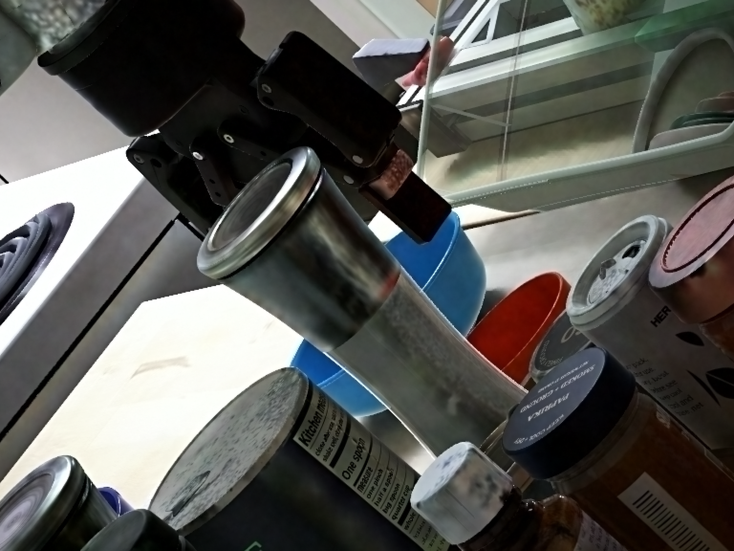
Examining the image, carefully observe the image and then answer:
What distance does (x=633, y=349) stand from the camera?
1376 millimetres

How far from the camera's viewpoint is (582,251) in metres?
1.826

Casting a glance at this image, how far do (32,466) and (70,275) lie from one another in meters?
0.302

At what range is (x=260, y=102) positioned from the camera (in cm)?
162.2

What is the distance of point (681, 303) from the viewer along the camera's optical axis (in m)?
1.312

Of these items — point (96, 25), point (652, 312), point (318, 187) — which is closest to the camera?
point (652, 312)

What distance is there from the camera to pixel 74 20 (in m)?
1.602

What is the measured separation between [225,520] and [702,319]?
8.68 inches

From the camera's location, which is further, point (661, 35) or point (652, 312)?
point (661, 35)

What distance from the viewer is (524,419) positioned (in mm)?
1354

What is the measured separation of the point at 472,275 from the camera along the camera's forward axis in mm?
1849

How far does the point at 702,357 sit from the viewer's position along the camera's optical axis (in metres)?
1.374

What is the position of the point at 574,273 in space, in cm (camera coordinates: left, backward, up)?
(-9.6, -181.2, 0.1)

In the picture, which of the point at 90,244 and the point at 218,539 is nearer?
the point at 218,539

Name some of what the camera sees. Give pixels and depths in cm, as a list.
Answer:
- salt grinder (319,234): 147.2 cm

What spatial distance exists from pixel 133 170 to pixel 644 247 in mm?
1312

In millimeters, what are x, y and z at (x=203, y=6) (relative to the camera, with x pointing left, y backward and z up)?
(68, -1625, 111)

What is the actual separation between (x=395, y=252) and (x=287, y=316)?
1.430 ft
